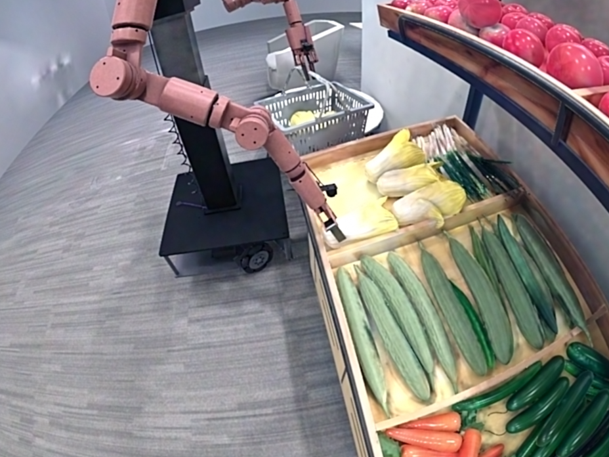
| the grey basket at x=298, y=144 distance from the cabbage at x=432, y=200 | 51.4 cm |
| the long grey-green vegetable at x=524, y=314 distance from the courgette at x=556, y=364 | 13.5 cm |
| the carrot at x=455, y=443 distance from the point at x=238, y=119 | 69.2 cm |
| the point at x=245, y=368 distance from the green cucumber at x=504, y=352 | 99.1 cm |
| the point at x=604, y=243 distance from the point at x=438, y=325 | 52.4 cm |
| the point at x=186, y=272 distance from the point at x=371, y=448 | 111.4 cm |
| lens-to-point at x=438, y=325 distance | 53.6 cm |
